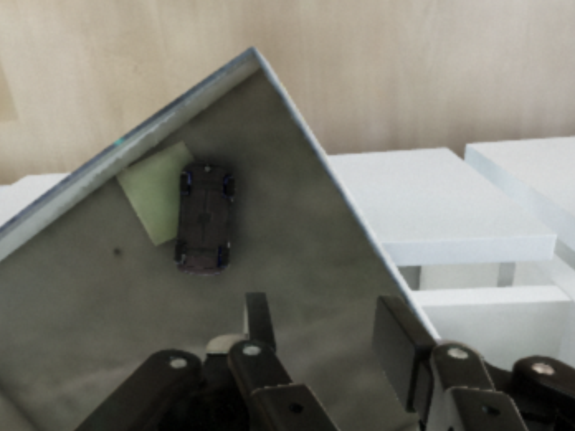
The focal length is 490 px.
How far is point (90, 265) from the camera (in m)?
0.337
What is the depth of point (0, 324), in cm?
36.1
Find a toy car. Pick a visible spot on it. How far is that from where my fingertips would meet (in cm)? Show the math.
Where the fingertips would meet: pixel (320, 318), depth: about 17.0 cm
Toy car: pixel (197, 185), depth: about 29.1 cm
Forward = object depth - fingertip depth = 29.1 - 17.0 = 12.1 cm
Right of the fingertips: about -5.3 cm
Down from the fingertips: about -6.5 cm
Total distance = sqrt(forward^2 + right^2 + down^2) = sqrt(12.1^2 + (-5.3)^2 + (-6.5)^2) = 14.7 cm
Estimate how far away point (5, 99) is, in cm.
69.2
